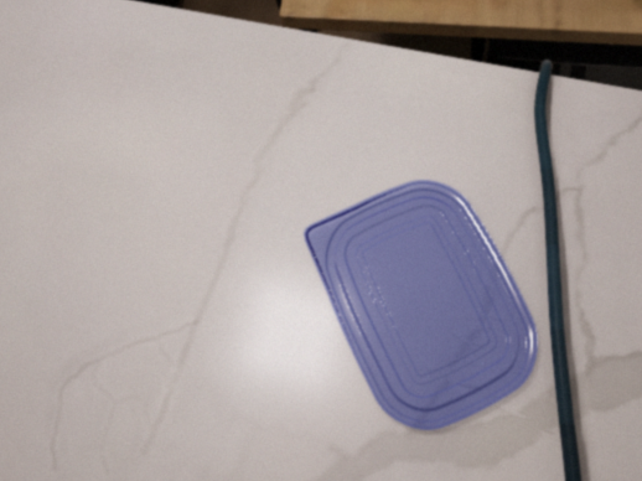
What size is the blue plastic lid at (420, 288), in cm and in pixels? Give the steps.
Real size ≈ 16.4 cm
Opposite edges: (376, 194), (478, 411)
Size in pixels = √((478 - 376)² + (411 - 194)²) = 240 px
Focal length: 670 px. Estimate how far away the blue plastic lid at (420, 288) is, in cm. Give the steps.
Distance from the camera = focal length · real size / size in pixels = 670 · 16.4 / 240 = 45.8 cm
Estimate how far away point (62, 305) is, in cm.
47.8
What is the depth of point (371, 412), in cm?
44.0
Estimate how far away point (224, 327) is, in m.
0.467
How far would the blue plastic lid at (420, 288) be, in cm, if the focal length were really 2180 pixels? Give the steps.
Distance from the camera = focal length · real size / size in pixels = 2180 · 16.4 / 240 = 149.0 cm
